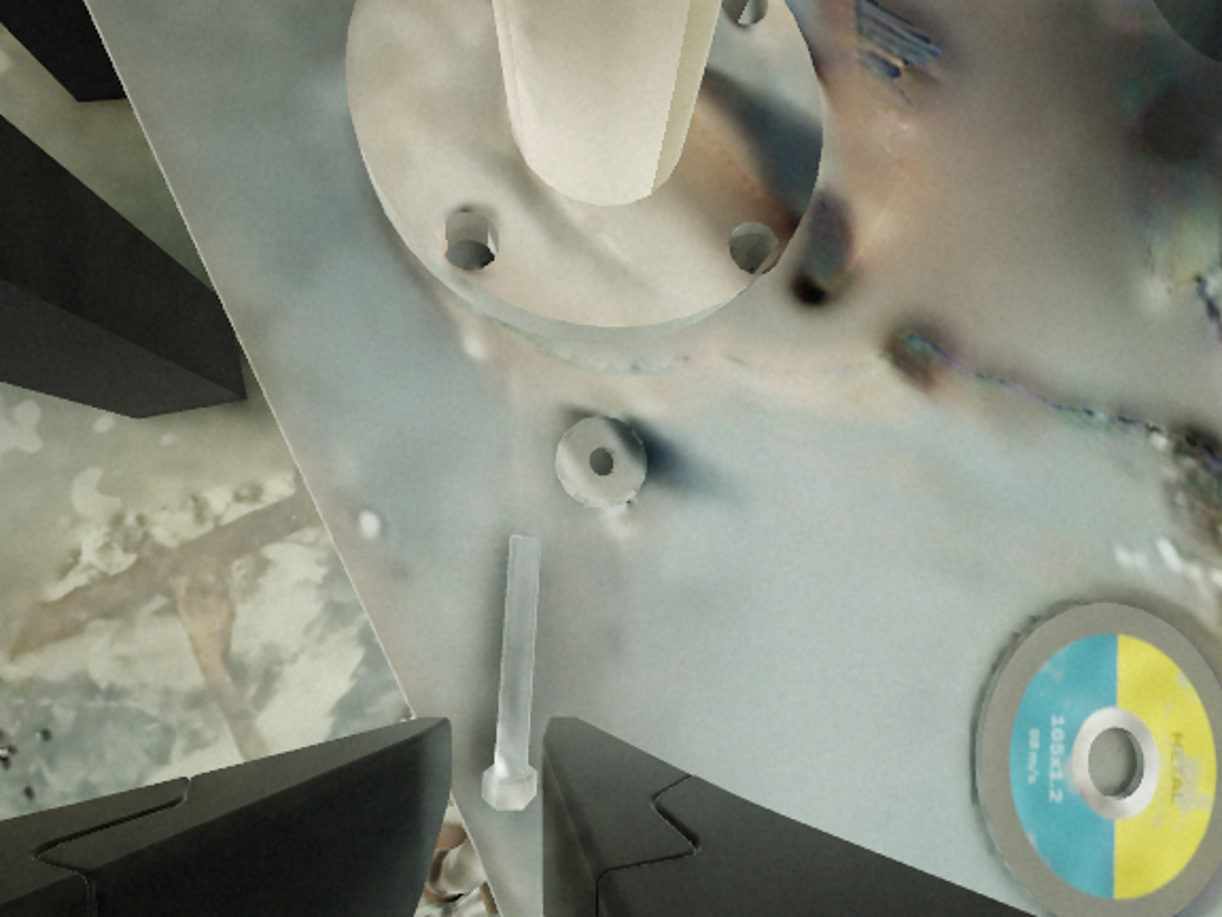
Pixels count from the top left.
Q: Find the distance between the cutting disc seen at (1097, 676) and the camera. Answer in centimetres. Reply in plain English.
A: The distance from the camera to the cutting disc seen at (1097, 676) is 12.8 centimetres.
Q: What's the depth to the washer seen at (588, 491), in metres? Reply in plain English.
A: The z-distance from the camera to the washer seen at (588, 491) is 0.109 metres.
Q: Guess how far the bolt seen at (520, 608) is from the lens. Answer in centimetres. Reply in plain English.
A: Looking through the camera, the bolt seen at (520, 608) is about 10.3 centimetres away.
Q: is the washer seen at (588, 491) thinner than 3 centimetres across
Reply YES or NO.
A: YES
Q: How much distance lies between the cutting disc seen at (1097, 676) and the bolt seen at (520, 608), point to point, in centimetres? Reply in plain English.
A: The direct distance between the cutting disc seen at (1097, 676) and the bolt seen at (520, 608) works out to 13.6 centimetres.
